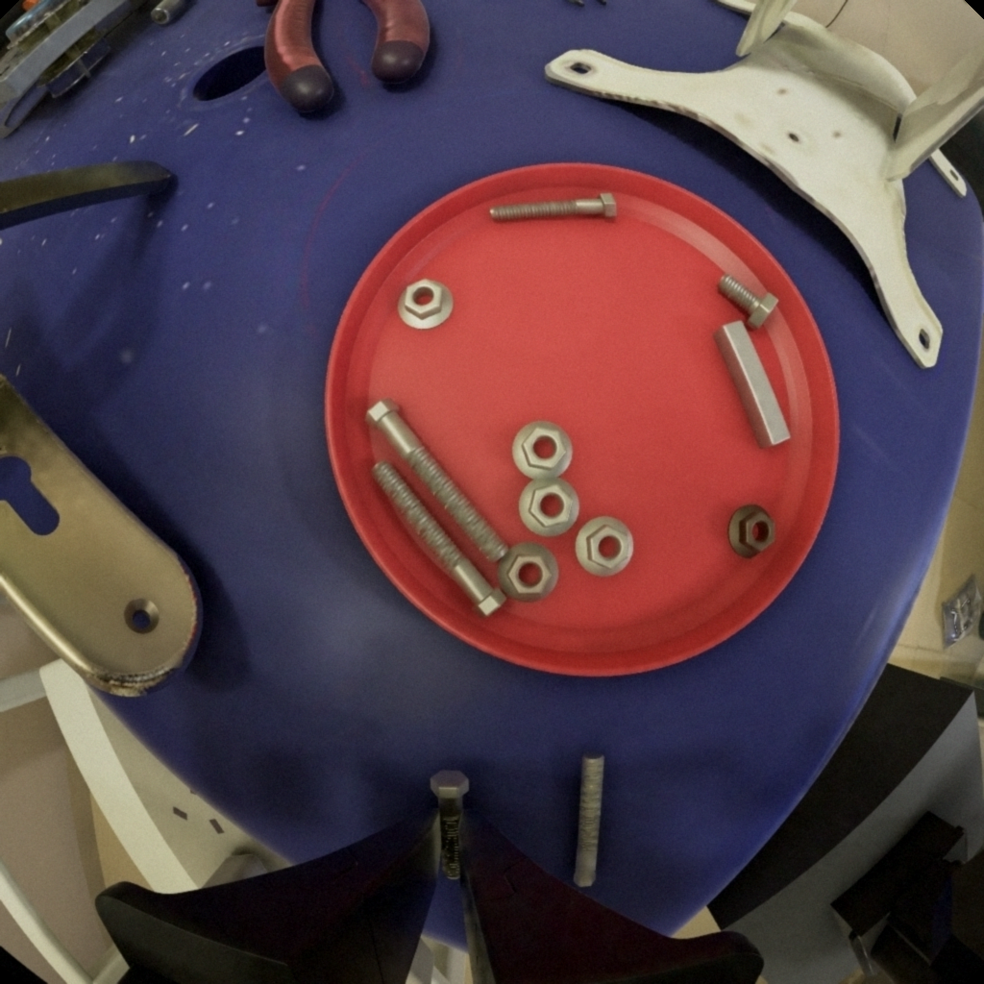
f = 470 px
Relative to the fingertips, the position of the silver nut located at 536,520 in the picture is higher.
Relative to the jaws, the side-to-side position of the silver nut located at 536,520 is 0.019m to the right.
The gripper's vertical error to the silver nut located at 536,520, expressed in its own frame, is 0.073m up.
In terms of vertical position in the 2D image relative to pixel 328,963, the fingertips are further up.
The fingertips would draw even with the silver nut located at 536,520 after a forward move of 0.007m.
